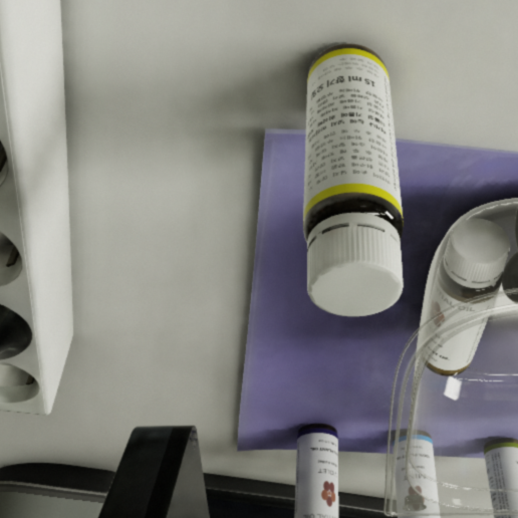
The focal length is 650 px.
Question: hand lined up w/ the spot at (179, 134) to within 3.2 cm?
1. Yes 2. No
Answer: 2.

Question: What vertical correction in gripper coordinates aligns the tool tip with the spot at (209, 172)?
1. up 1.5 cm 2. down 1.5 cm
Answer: 2.

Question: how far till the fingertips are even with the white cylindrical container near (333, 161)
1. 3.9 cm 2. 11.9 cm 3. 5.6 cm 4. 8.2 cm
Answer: 4.

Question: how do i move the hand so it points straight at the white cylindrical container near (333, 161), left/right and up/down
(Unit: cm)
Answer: left 0.5 cm / up 1.3 cm

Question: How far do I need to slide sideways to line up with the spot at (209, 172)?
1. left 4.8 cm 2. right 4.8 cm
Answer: 1.

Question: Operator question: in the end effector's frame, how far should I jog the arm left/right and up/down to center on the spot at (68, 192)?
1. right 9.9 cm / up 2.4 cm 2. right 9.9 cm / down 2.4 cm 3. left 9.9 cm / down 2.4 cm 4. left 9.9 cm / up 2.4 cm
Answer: 3.

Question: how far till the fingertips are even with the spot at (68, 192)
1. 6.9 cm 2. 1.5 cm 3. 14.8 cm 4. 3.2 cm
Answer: 3.

